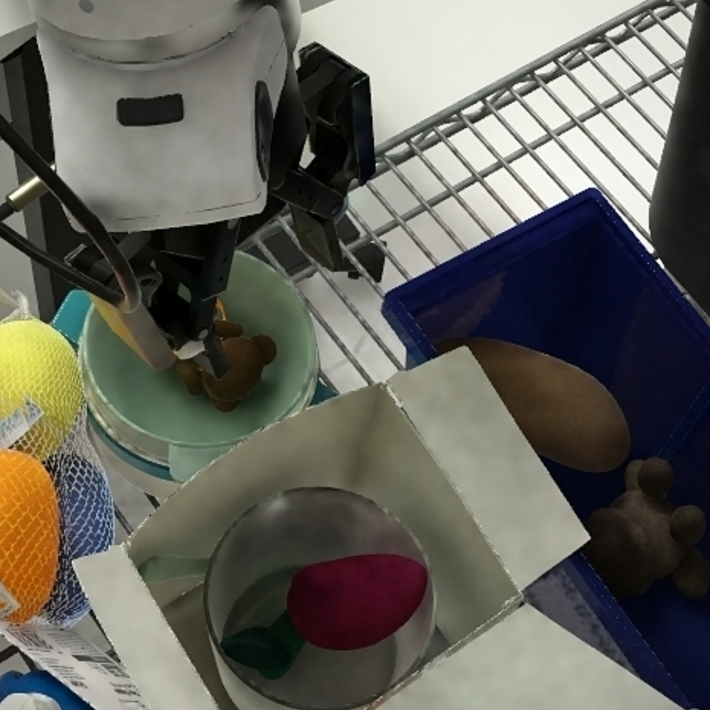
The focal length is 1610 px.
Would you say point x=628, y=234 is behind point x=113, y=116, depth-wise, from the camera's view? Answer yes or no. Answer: yes
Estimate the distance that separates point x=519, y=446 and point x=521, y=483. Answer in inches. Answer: 0.7 inches
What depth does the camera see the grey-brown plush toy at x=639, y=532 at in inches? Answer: 32.5 inches
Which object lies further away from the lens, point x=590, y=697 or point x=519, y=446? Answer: point x=519, y=446
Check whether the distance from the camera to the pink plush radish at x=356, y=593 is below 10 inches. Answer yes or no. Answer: no
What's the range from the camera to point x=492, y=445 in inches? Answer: 29.0 inches
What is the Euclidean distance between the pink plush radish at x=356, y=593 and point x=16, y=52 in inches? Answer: 11.7 inches
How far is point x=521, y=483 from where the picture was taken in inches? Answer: 28.7 inches
